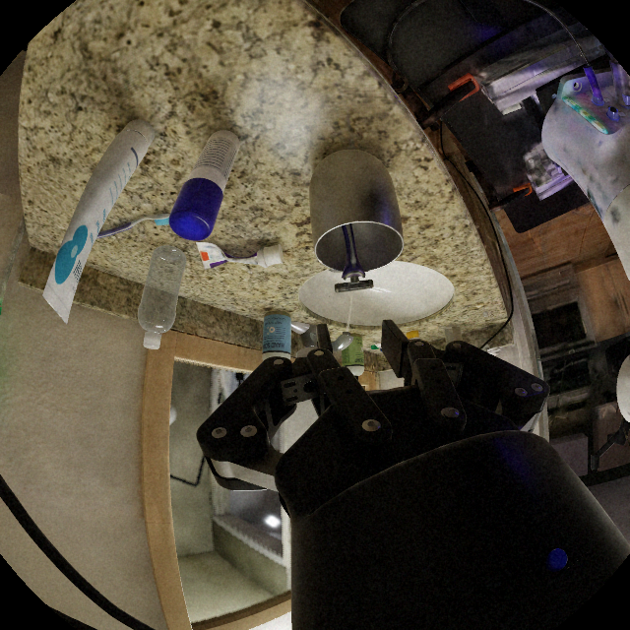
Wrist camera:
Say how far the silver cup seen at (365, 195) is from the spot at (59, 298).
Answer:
Looks like 238mm.
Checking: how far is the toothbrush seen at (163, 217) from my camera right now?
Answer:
Somewhere near 306mm.
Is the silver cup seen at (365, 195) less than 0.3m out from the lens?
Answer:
Yes.
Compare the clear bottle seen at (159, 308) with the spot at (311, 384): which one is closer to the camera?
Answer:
The nearer one is the spot at (311, 384).
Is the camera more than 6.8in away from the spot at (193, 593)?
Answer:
Yes.
